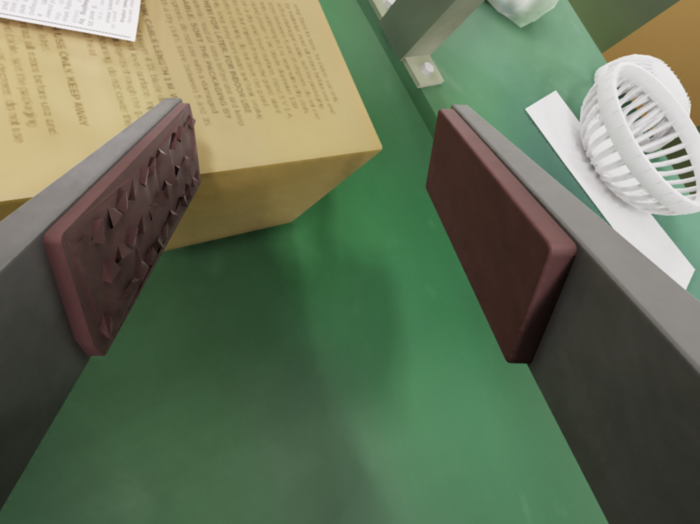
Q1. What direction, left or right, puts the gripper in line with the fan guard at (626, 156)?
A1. right

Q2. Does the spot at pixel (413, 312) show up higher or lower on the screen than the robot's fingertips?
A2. lower

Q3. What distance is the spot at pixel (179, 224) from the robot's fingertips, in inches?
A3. 4.1

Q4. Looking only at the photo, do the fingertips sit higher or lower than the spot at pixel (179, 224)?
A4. higher

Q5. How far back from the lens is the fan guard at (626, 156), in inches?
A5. 15.5

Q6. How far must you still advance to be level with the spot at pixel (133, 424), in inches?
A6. 0.7

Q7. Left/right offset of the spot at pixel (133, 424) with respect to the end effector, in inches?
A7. left 3.1

